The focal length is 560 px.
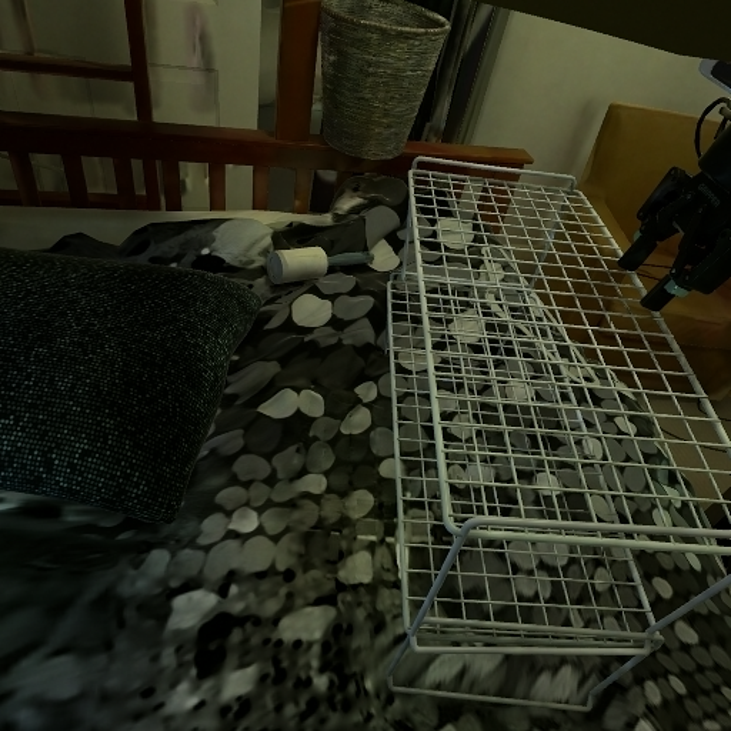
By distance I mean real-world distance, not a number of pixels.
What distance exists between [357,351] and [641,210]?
0.530 metres

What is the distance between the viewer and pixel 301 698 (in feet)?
1.948

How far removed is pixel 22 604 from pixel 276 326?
0.546m

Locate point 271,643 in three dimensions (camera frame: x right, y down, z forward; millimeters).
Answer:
(-104, 309, 627)

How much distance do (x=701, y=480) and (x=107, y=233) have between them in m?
2.017

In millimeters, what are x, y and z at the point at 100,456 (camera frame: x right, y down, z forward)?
(-319, 109, 677)

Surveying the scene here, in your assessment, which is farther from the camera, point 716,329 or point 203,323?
point 716,329

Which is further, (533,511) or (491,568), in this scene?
(533,511)

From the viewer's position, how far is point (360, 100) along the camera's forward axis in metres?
1.151

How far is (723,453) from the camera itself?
2097 millimetres

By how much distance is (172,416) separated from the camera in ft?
2.384

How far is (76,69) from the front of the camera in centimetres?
113.2

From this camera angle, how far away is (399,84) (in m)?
1.131

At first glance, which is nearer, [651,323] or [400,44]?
[400,44]

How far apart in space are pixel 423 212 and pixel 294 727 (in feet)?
3.574

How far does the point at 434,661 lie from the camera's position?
2.117 feet

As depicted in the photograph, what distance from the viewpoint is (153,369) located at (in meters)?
0.754
